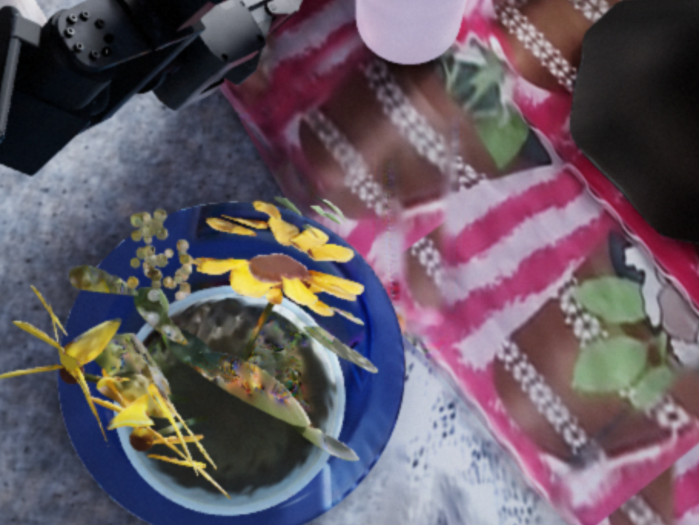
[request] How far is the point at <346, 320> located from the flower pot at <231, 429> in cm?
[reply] 12.7 centimetres
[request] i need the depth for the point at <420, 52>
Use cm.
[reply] 84.8 centimetres
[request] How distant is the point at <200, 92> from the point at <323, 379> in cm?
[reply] 17.5 centimetres
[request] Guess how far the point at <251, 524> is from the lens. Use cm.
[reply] 75.6 centimetres
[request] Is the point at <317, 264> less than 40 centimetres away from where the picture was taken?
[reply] No
